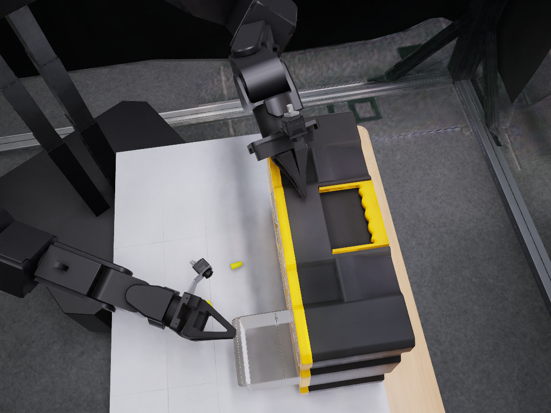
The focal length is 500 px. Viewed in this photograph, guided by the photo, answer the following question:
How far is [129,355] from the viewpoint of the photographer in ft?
3.13

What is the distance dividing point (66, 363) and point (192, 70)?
125.9 centimetres

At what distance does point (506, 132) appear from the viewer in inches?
75.92

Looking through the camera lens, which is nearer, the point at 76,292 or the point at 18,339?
the point at 76,292

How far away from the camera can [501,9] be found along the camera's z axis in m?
1.71

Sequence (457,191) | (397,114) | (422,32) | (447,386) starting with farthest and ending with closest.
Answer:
1. (422,32)
2. (397,114)
3. (457,191)
4. (447,386)

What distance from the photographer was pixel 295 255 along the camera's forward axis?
0.70 metres

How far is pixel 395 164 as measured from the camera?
6.167ft

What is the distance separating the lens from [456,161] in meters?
1.88

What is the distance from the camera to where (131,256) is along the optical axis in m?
1.05

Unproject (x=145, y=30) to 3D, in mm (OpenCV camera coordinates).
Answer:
(-525, -709, 2007)

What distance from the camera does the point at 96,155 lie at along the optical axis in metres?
1.36

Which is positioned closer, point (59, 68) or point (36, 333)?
point (59, 68)

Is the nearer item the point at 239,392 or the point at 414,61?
the point at 239,392

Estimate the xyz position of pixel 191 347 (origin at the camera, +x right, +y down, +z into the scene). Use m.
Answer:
(-0.162, 0.271, 0.959)

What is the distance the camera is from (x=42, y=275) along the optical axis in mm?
867

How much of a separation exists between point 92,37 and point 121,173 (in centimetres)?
111.3

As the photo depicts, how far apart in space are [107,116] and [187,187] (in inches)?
30.26

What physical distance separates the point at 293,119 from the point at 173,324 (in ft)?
1.35

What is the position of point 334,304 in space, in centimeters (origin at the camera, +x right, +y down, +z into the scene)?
(7.9, 13.1, 66.7)

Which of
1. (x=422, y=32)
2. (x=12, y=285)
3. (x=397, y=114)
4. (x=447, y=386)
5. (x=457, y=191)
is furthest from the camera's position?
(x=422, y=32)

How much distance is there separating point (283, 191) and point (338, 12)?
1.48m

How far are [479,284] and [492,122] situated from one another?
631 mm
